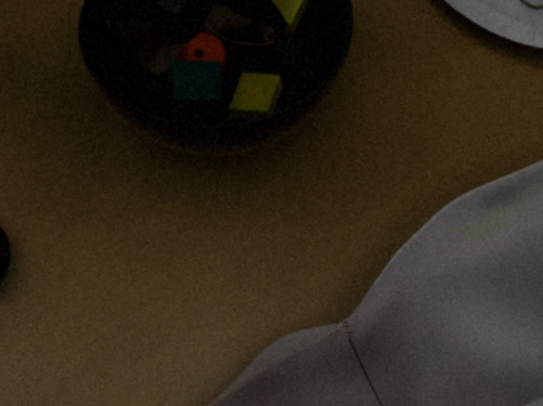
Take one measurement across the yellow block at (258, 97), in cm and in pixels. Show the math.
Real size ≈ 2.8 cm
Edge pixels: (235, 90), (277, 103)
Size in pixels = √((277 − 235)² + (103 − 90)²) = 44 px
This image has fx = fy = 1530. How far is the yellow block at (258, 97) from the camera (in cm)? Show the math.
Distance from the camera = focal length × real size / size in pixels = 1530 × 2.8 / 44 = 97.4 cm
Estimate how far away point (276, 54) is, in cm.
101.7
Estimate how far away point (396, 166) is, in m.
0.96
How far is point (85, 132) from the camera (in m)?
0.98
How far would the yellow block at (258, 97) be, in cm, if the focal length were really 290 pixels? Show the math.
Distance from the camera = focal length × real size / size in pixels = 290 × 2.8 / 44 = 18.5 cm
